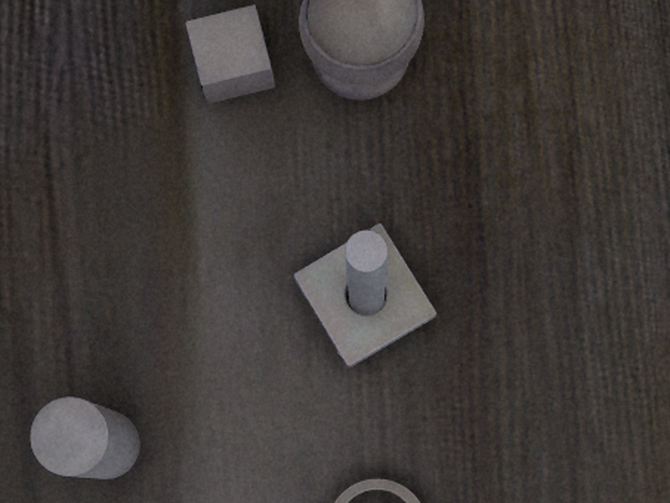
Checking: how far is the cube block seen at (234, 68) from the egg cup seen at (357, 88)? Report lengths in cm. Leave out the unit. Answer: 5.6
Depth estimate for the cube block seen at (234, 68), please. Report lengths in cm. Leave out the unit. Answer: 64.3
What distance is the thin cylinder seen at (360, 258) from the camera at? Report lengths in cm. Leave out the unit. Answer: 54.1
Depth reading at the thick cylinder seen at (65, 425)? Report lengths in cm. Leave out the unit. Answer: 56.0
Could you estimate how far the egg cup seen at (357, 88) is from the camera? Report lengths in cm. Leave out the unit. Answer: 66.5
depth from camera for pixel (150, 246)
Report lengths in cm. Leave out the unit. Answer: 66.2
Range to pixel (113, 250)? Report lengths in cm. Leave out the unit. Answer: 66.2
